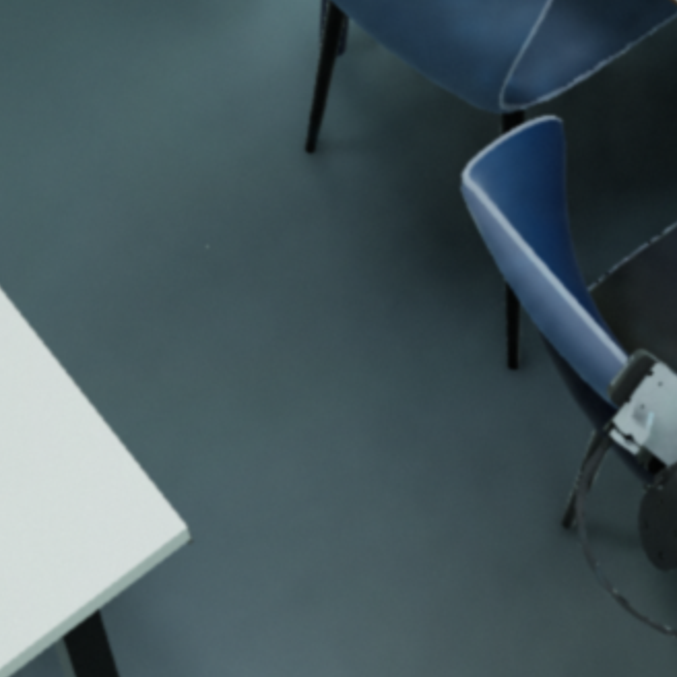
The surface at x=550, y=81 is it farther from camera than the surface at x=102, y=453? yes
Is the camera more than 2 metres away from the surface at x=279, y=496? yes
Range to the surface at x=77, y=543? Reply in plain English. The surface at x=77, y=543 sits about 1.99 metres away.
